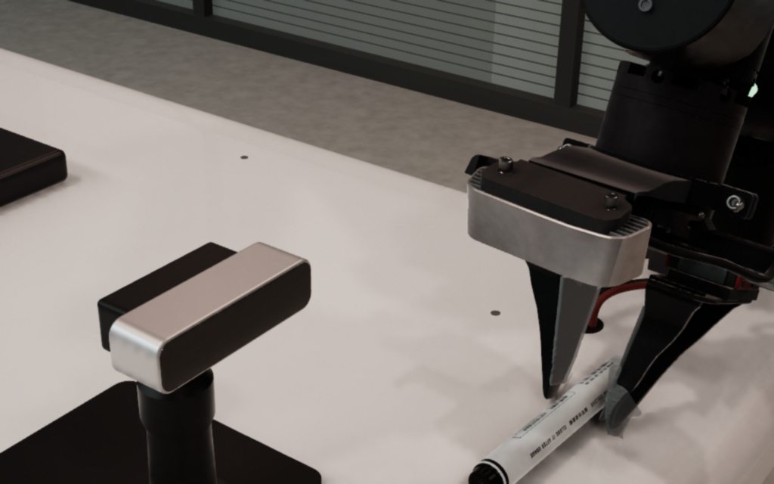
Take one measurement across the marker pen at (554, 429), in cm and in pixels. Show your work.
Physical span ~ 1.5 cm
Opposite edges: (541, 412), (563, 441)
Span in pixels = sqrt((563 - 541)**2 + (441 - 412)**2) = 36 px
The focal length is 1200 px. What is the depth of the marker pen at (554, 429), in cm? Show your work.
Distance from the camera = focal length * physical span / span in pixels = 1200 * 1.5 / 36 = 50.0 cm
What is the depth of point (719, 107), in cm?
49.3
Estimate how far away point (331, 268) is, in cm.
66.2
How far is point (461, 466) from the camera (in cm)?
50.8
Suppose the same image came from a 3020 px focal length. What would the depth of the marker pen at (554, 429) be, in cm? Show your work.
Distance from the camera = focal length * physical span / span in pixels = 3020 * 1.5 / 36 = 125.8 cm
